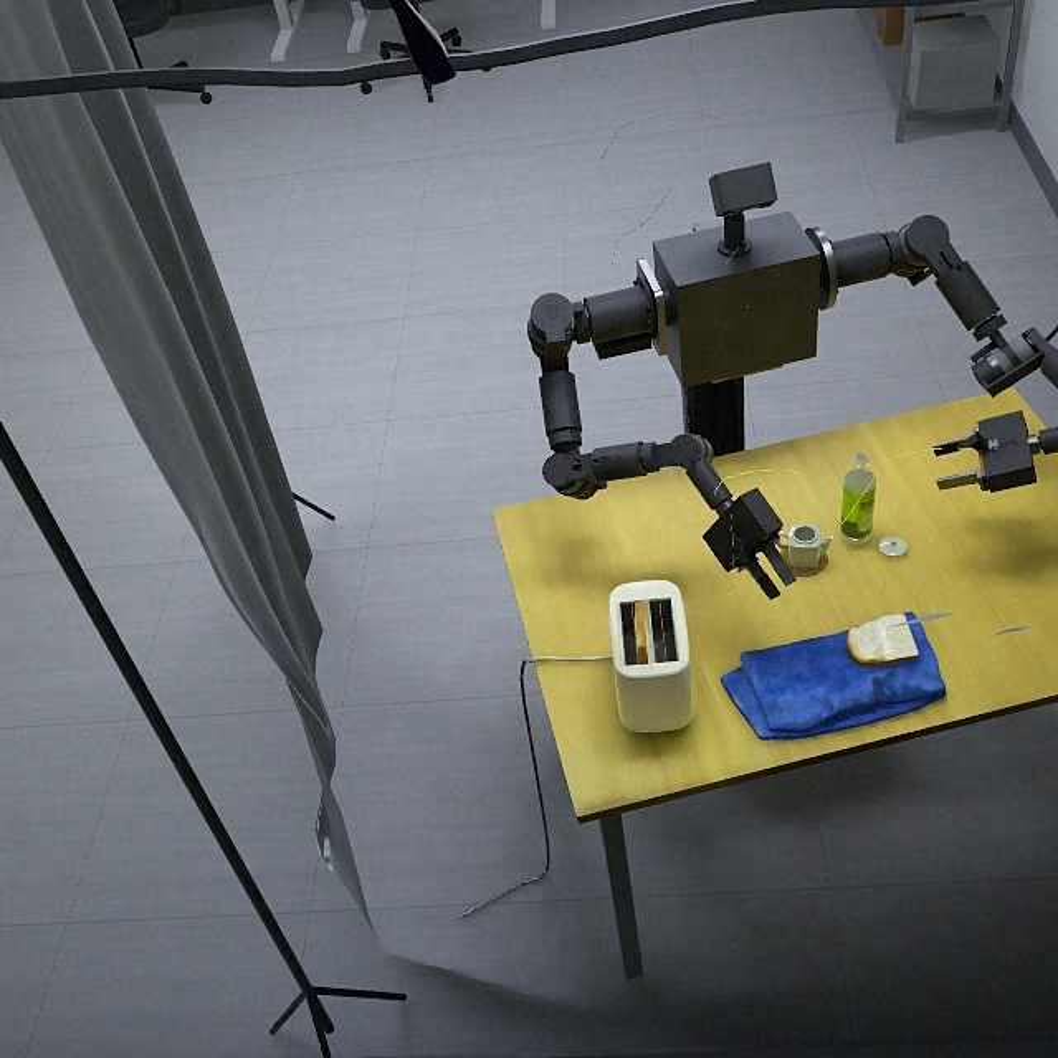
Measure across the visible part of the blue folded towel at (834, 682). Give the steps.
True span ≈ 37.3 cm
Opposite edges: (734, 703), (937, 661)
Apparent span = √((937 - 734)² + (703 - 661)²) = 207 px
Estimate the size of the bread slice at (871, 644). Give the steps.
True span ≈ 12.1 cm
Opposite edges: (848, 650), (912, 634)
Apparent span = √((912 - 848)² + (650 - 634)²) = 66 px
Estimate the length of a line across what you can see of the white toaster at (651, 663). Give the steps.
True span ≈ 27.0 cm
Opposite edges: (643, 582), (658, 730)
Apparent span = √((658 - 643)² + (730 - 582)²) = 149 px
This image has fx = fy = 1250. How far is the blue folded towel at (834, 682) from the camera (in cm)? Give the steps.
Depth = focal length · true span / apparent span = 1250 · 37.3 / 207 = 225.2 cm
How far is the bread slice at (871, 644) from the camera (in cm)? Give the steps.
Depth = focal length · true span / apparent span = 1250 · 12.1 / 66 = 229.2 cm
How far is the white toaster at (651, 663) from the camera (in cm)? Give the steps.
Depth = focal length · true span / apparent span = 1250 · 27.0 / 149 = 226.5 cm
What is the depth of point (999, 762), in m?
2.986
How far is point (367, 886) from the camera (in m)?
2.969
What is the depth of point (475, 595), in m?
3.594
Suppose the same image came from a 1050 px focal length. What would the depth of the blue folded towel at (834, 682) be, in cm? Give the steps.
Depth = focal length · true span / apparent span = 1050 · 37.3 / 207 = 189.2 cm
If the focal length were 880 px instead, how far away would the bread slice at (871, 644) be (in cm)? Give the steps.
Depth = focal length · true span / apparent span = 880 · 12.1 / 66 = 161.3 cm
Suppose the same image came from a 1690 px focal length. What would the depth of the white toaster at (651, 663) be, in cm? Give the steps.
Depth = focal length · true span / apparent span = 1690 · 27.0 / 149 = 306.2 cm
